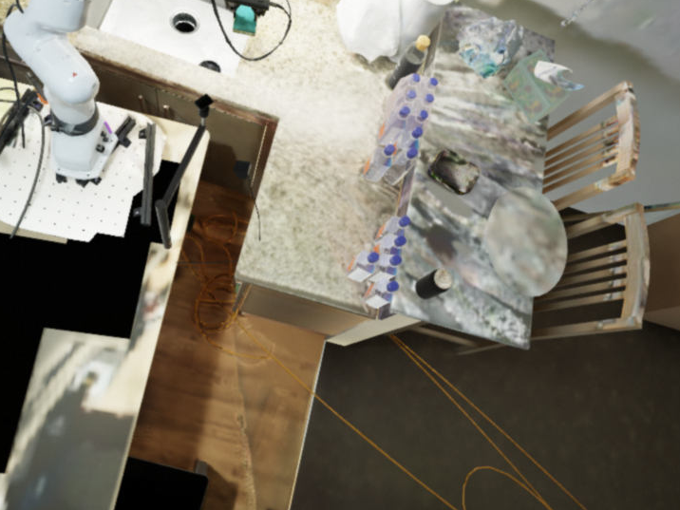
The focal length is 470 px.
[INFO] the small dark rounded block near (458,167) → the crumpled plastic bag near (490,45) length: 0.46m.
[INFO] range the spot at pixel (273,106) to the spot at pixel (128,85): 0.53m.
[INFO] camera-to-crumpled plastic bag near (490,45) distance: 1.63m.
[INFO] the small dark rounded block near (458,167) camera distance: 1.51m.
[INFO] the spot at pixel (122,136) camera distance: 1.44m.
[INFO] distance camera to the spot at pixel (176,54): 1.72m.
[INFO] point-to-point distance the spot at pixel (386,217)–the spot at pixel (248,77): 0.67m.
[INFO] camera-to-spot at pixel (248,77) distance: 1.60m.
